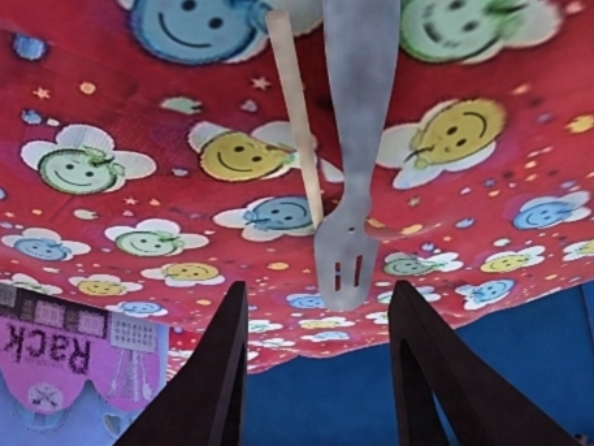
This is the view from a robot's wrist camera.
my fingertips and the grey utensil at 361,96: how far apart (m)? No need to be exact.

0.05 meters

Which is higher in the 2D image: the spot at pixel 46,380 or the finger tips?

the finger tips

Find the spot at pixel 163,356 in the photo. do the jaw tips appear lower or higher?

higher

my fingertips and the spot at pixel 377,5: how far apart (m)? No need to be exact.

0.07 meters

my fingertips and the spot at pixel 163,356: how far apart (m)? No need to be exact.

0.24 meters

